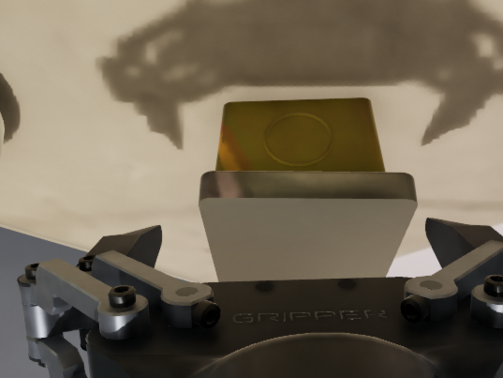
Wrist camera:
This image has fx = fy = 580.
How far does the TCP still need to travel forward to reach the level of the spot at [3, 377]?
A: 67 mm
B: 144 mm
A: 67 mm

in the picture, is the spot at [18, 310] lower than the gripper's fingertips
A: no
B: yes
B: yes

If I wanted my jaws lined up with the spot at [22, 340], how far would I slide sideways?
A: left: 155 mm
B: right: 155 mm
A: left: 155 mm

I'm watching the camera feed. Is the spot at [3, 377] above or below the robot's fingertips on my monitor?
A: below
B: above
A: below

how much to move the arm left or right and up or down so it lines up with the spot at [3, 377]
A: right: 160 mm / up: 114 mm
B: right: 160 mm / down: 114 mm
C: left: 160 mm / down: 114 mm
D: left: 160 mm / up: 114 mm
C: left: 160 mm / down: 114 mm

